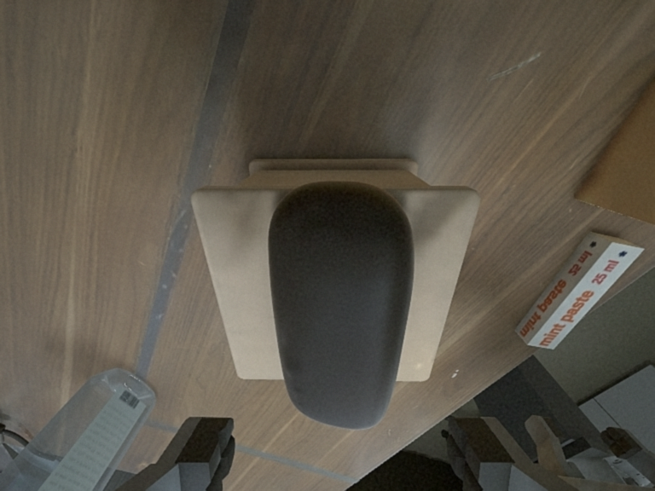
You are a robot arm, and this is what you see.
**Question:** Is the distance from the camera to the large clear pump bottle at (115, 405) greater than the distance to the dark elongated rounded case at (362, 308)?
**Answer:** yes

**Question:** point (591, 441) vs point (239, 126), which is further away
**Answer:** point (591, 441)

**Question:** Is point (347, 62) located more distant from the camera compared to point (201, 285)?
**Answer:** no

